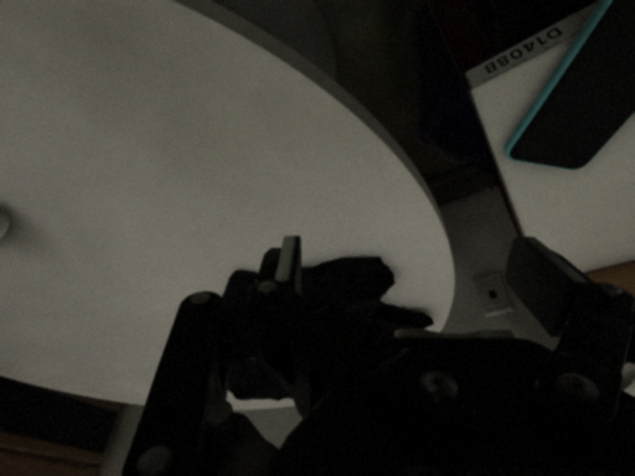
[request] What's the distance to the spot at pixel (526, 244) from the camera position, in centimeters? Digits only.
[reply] 14
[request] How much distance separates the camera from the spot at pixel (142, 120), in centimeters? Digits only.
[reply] 30
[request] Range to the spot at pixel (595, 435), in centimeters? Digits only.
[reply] 7
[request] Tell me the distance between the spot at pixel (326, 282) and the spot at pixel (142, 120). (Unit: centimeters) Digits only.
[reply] 24
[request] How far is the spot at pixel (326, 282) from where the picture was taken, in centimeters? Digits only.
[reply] 43
